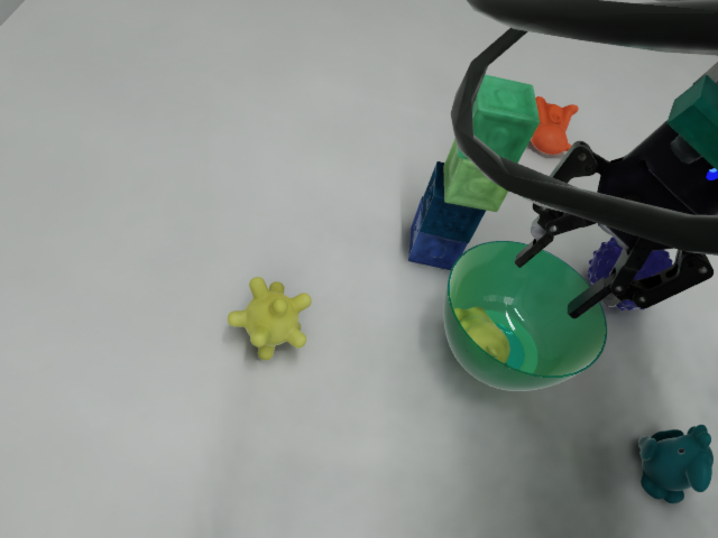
[request] Of the teal toy seen at (x=691, y=467) and the spot at (x=255, y=231), which has the smaller depth?
[reply] teal toy seen at (x=691, y=467)
[request] what is distance of the yellow spiky toy seen at (x=281, y=323) to the camera
I need it in meters.
[reply] 0.493
[request] How far does the dark blue block seen at (x=440, y=213) lie from the point of view of this shot in meters?
[reply] 0.566
[request] From the yellow spiky toy seen at (x=281, y=323), how far is the spot at (x=389, y=446) in meters?
[reply] 0.144
[request] Please determine how far apart the teal toy seen at (x=691, y=467) and the dark blue block seen at (x=440, y=213) are. I need it in meters.
[reply] 0.311
[request] I'd like the distance from the camera to the spot at (x=337, y=438). I need it in meters.
[reply] 0.490
